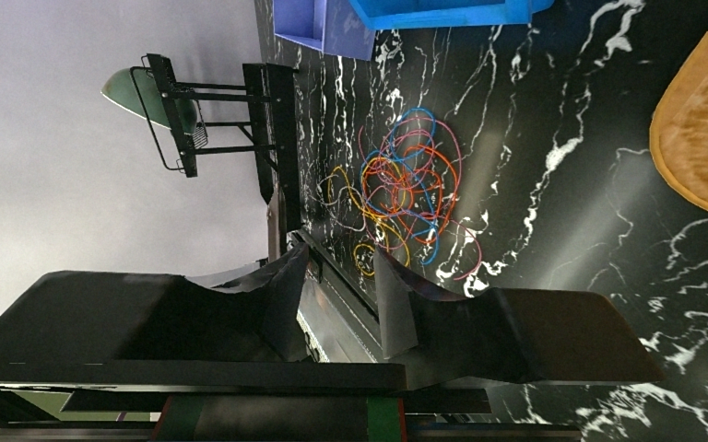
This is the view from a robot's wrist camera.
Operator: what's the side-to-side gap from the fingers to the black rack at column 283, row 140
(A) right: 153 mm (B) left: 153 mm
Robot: (B) left: 153 mm
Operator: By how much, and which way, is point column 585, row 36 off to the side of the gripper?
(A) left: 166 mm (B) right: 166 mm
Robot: (B) right: 166 mm
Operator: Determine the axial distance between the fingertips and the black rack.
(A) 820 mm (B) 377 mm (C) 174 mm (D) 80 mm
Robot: (B) 377 mm
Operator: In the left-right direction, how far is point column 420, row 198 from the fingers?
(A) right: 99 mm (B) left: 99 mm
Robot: (A) right: 99 mm
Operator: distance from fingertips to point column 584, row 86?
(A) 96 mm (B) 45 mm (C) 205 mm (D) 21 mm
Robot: (C) 205 mm
